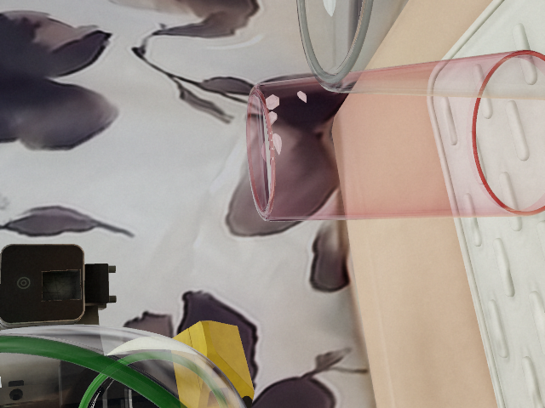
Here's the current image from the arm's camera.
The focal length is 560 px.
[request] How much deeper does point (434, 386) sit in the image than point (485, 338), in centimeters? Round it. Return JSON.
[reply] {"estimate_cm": 8}
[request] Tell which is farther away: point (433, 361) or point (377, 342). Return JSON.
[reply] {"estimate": "point (377, 342)"}
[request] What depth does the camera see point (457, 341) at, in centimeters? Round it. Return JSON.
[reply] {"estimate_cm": 38}
